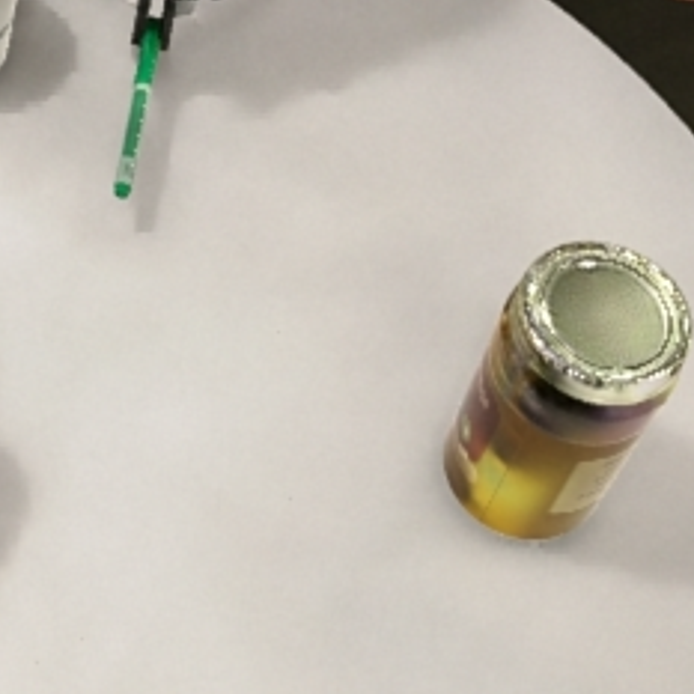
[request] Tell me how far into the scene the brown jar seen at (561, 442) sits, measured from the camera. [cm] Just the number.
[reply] 84.2
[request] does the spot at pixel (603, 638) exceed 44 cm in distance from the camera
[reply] yes
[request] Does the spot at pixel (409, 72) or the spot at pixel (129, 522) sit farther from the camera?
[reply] spot at pixel (409, 72)
